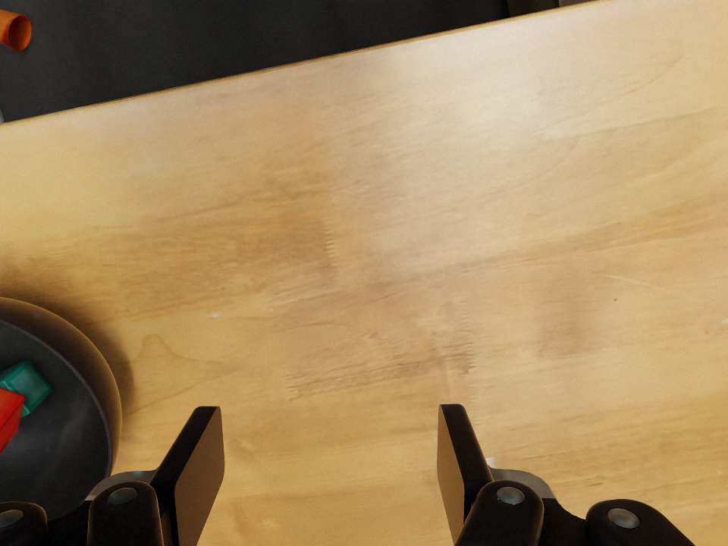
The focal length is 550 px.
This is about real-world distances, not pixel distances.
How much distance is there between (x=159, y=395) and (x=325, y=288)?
149 mm

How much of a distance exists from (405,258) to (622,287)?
14.7cm

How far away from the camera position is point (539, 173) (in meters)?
0.345

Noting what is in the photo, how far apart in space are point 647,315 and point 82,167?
38.3 centimetres

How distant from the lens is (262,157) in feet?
1.123

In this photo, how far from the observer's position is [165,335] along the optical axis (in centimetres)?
38.6

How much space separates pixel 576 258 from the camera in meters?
0.365

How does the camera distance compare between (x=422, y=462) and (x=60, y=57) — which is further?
(x=60, y=57)

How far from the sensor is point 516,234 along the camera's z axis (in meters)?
0.359

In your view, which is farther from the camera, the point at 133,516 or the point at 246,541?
the point at 246,541

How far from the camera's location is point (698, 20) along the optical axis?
315mm

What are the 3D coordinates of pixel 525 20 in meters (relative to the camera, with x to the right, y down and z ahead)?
(0.091, -0.143, 0.315)

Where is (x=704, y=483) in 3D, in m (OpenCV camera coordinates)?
(0.261, 0.161, 0.428)

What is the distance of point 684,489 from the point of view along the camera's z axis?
1.412 ft

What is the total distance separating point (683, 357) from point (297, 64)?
32.5 centimetres

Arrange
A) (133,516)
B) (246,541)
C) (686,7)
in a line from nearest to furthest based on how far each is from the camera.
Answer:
(133,516), (686,7), (246,541)

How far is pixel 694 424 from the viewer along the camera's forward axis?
409 mm
